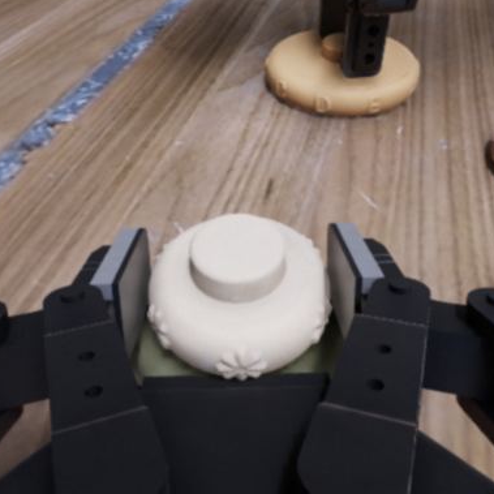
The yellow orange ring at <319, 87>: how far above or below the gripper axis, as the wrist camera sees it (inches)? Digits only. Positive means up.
+1.2
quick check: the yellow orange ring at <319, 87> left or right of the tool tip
right
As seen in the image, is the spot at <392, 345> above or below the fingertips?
below
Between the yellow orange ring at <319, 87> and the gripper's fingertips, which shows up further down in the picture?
the gripper's fingertips
